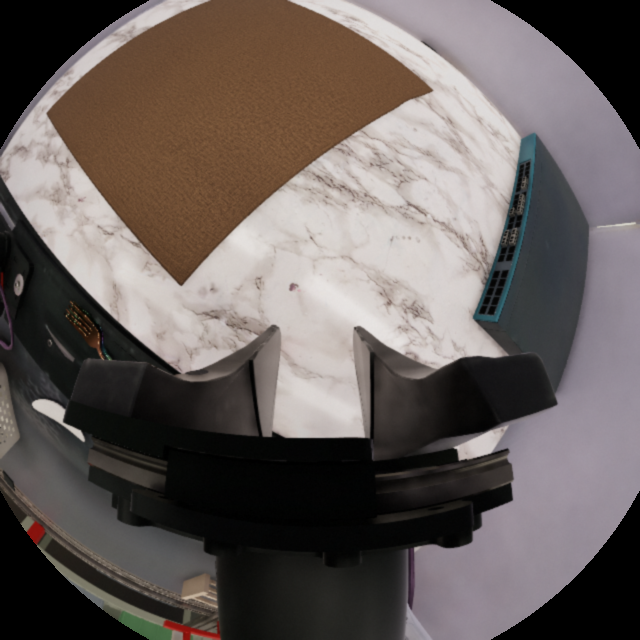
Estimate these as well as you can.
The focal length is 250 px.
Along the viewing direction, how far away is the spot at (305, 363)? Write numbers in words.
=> twenty-five centimetres
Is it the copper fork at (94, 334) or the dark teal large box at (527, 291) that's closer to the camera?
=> the copper fork
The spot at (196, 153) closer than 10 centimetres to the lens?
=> no
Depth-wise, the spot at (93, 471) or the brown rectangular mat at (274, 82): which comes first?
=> the spot at (93, 471)
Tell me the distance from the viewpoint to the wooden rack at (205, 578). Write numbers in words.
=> twenty-four centimetres
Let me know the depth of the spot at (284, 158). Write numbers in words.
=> twenty-three centimetres
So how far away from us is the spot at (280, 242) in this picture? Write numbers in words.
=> twenty-four centimetres
